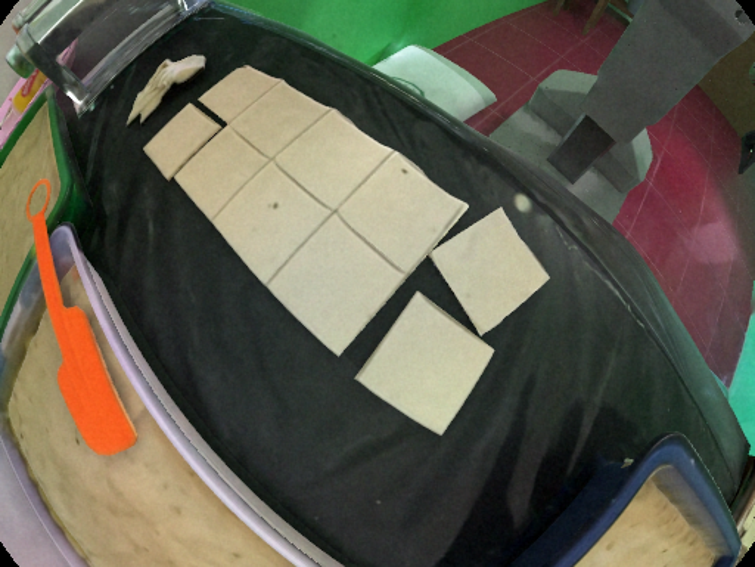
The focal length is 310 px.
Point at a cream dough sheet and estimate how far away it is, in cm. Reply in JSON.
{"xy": [429, 363], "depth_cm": 14.8}
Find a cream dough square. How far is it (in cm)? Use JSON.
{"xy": [214, 169], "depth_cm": 17.2}
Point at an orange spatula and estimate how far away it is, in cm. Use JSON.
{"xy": [106, 437], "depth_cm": 12.1}
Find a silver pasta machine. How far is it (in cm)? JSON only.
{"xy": [93, 93], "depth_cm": 19.9}
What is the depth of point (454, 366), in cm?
14.7
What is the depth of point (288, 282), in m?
0.157
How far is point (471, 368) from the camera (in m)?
0.147
